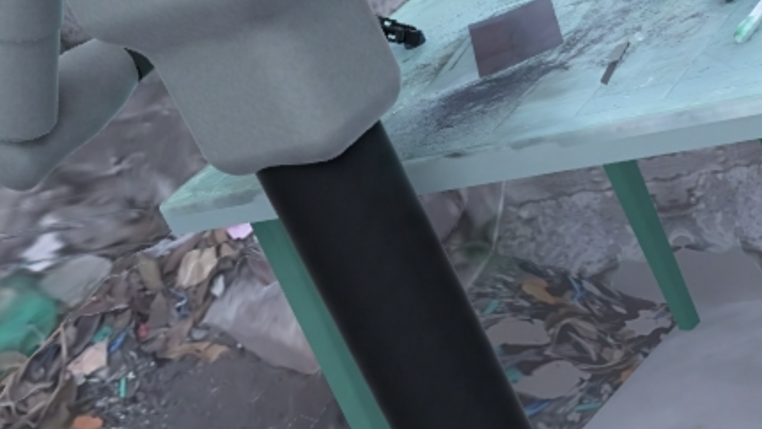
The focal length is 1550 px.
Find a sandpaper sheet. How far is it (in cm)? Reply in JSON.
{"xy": [537, 36], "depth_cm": 179.2}
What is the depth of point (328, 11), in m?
1.408
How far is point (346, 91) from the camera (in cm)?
140.9
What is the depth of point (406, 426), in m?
1.530
